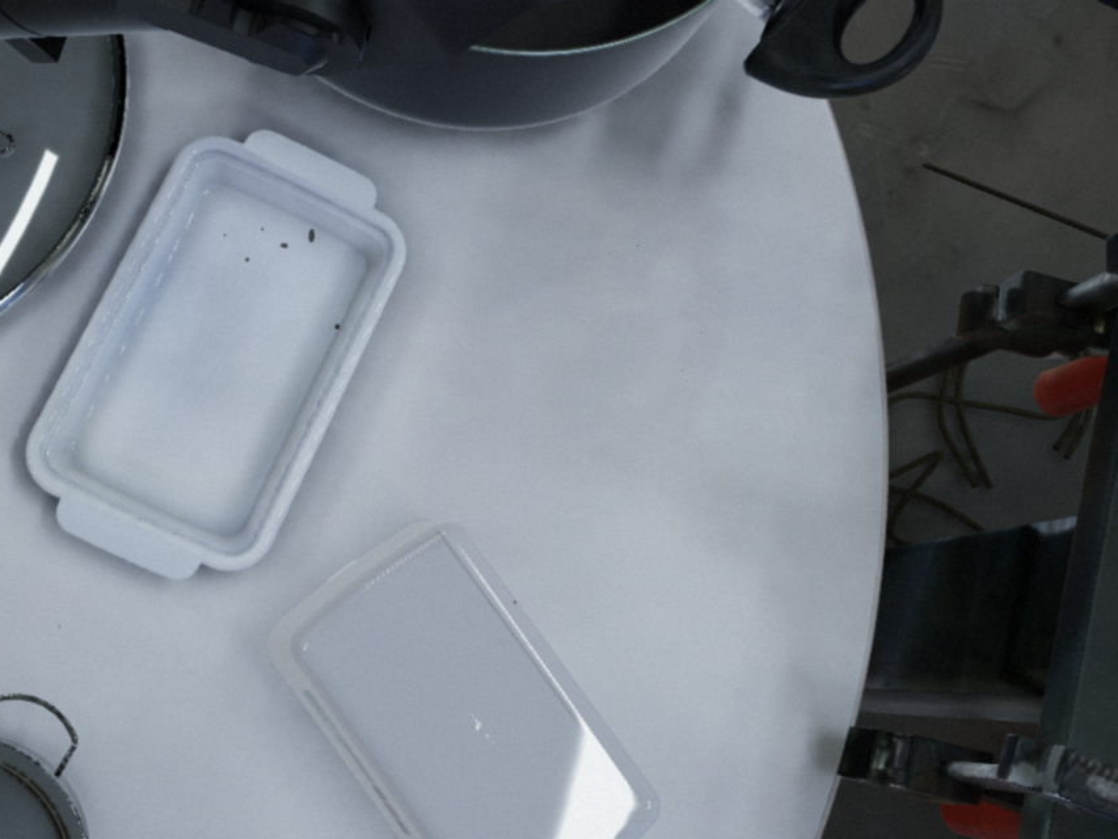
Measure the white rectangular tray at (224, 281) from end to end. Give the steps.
Real size: about 17.9 cm
Opposite edges: (117, 555), (318, 153)
Size in the image = sqrt((318 - 117)^2 + (555 - 153)^2) = 449 px
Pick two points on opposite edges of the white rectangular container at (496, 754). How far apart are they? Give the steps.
Real size: about 9.2 cm
Opposite edges: (367, 793), (557, 655)
Size in the image = sqrt((557 - 367)^2 + (793 - 655)^2) = 235 px
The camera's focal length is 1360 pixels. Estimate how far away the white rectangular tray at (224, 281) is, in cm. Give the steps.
Depth = focal length * real size / size in the image = 1360 * 17.9 / 449 = 54.2 cm
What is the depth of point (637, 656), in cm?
56.5
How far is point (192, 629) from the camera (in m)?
0.53
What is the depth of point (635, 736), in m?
0.56
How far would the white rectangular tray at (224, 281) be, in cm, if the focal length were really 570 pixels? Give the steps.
Depth = focal length * real size / size in the image = 570 * 17.9 / 449 = 22.7 cm
